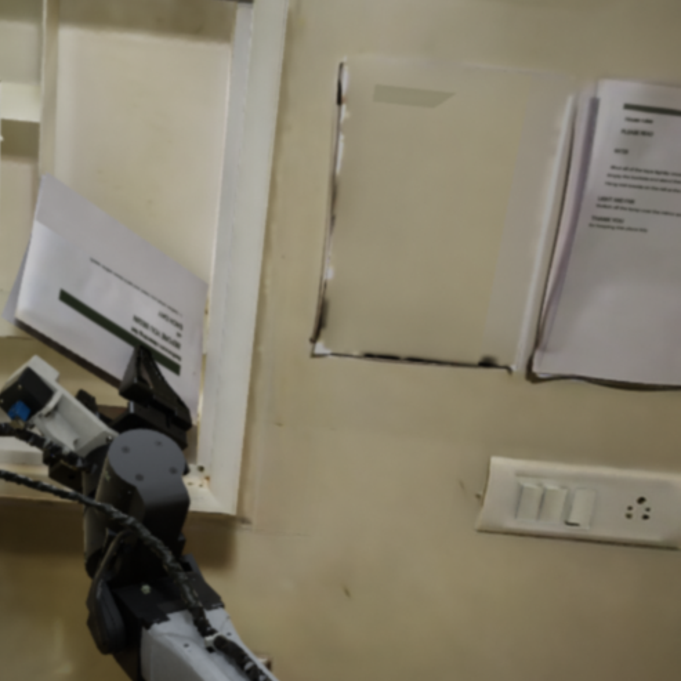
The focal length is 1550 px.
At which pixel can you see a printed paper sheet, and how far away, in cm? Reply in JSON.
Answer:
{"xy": [105, 304], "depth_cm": 130.4}

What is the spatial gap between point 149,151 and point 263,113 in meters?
0.171

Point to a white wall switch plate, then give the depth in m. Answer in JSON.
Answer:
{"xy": [638, 497], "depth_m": 1.565}

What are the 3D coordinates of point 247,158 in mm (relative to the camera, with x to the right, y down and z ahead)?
(-76, -150, 1275)

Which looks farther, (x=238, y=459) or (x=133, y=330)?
(x=238, y=459)

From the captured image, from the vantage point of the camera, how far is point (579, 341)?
1.480 metres

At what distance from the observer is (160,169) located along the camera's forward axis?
1397mm

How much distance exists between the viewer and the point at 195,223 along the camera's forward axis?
4.667 ft

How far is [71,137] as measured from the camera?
4.530 feet

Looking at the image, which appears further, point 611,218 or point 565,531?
point 565,531

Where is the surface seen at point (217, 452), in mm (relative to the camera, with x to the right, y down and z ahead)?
(-111, 101, 1405)

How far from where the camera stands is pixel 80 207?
1.320 m

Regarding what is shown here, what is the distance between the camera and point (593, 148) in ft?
4.571

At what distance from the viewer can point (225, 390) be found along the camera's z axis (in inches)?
54.12

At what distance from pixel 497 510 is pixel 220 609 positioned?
0.516m

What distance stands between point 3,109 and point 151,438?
1.108 ft

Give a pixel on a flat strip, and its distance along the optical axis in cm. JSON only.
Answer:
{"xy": [394, 94], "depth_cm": 136.8}

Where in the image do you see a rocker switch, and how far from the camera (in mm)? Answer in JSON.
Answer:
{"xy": [531, 493], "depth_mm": 1553}

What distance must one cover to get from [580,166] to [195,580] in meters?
0.533

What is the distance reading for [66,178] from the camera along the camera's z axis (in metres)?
1.399

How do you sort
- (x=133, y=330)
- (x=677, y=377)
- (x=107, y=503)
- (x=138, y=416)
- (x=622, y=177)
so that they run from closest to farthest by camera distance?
1. (x=107, y=503)
2. (x=138, y=416)
3. (x=133, y=330)
4. (x=622, y=177)
5. (x=677, y=377)
